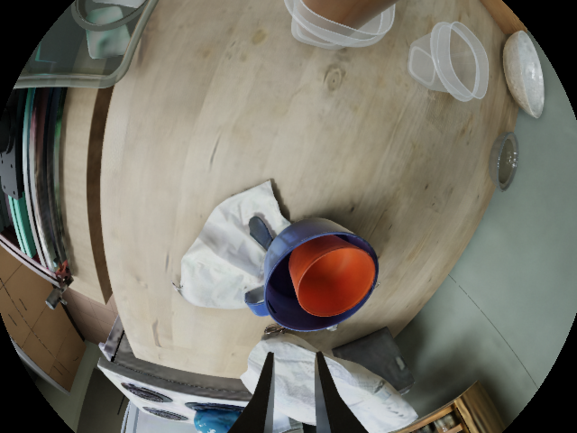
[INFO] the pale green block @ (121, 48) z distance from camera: 12.6 cm
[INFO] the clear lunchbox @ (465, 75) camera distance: 11.7 cm
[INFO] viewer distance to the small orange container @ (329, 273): 21.9 cm
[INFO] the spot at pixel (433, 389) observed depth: 23.5 cm
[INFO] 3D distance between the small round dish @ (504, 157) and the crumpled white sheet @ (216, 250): 44.3 cm
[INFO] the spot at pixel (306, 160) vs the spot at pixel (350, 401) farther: The spot at pixel (350, 401)
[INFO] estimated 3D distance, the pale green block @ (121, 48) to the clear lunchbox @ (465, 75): 36.4 cm
